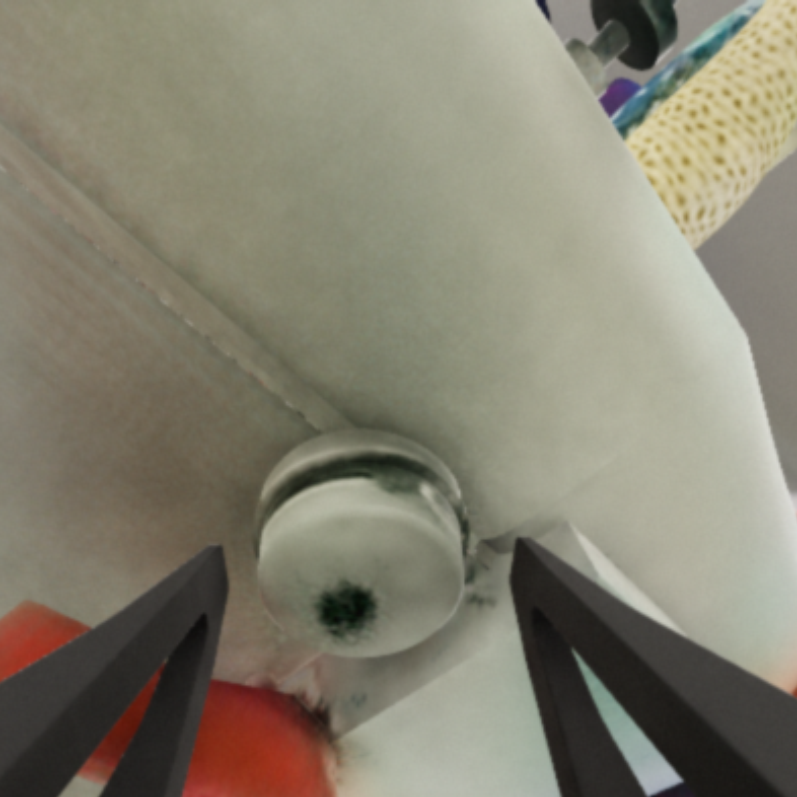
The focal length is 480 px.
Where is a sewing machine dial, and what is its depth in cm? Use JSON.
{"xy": [388, 540], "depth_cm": 9.8}
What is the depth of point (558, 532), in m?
0.130
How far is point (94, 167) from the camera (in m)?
0.088
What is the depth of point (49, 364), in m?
0.108
